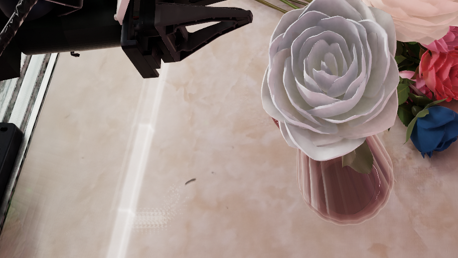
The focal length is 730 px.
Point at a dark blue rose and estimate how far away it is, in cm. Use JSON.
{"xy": [426, 133], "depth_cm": 78.4}
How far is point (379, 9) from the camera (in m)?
0.38
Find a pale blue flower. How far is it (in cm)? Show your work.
Position in the image: (317, 57)
Edge pixels: (266, 68), (397, 93)
Size in the image = sqrt((397 - 266)^2 + (93 - 68)^2) = 133 px
Real size ≈ 6.6 cm
Depth = focal length * real size / size in the image = 730 * 6.6 / 133 = 36.2 cm
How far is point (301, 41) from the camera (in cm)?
37.0
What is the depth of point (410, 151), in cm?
82.6
